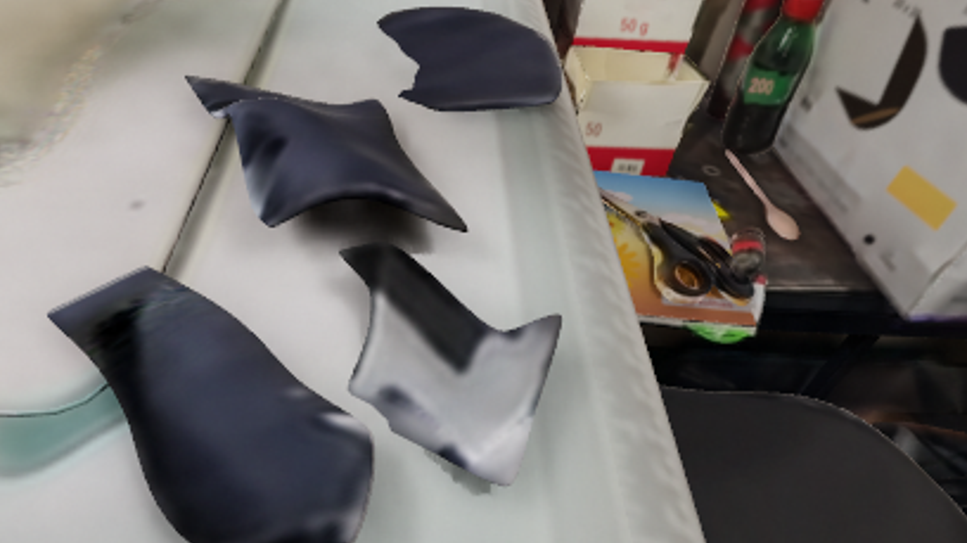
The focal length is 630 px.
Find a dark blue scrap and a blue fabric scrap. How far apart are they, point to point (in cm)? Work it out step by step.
Dark blue scrap: at (292, 133), depth ≈ 14.8 cm
Blue fabric scrap: at (247, 420), depth ≈ 10.5 cm
Difference across the image ≈ 6.2 cm
Depth difference = 14.8 - 10.5 = 4.3 cm
Total distance = √(difference across the image² + depth difference²) = √(6.2² + 4.3²) = 7.5 cm
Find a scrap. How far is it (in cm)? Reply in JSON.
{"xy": [418, 361], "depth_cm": 12.6}
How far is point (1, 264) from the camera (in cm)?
14.0
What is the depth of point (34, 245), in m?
0.145
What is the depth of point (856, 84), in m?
0.561
